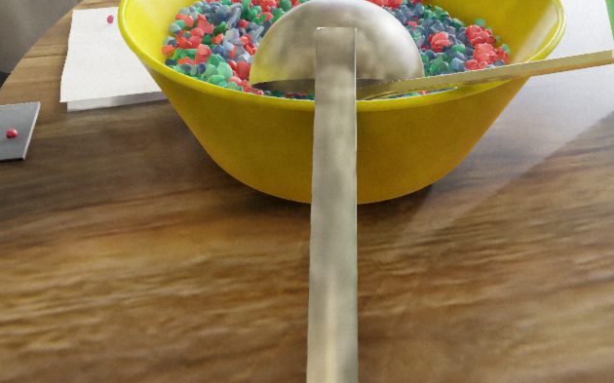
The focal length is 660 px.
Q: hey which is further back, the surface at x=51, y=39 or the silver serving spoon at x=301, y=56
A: The surface at x=51, y=39.
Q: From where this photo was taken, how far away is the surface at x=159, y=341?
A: 213 mm or so.
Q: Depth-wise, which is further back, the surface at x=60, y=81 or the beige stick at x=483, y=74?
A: I think the surface at x=60, y=81.
